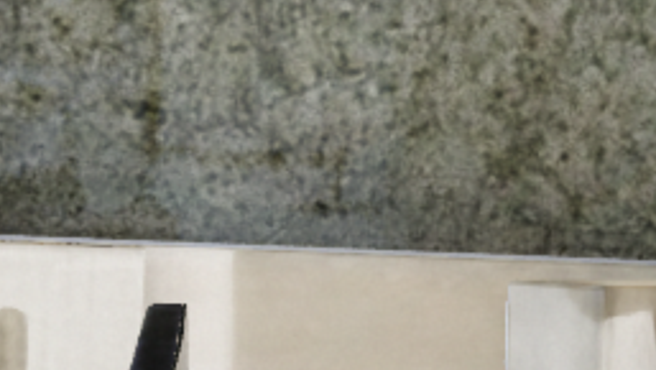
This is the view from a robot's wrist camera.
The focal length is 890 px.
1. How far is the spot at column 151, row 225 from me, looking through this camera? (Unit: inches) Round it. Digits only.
24
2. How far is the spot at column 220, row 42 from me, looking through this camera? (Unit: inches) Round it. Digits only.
25
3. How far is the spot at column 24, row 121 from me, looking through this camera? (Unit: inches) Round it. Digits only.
23
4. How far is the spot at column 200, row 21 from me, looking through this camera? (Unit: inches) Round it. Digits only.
25
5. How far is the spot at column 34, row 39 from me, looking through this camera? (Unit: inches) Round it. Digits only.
24
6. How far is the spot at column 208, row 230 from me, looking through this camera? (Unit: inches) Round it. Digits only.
24
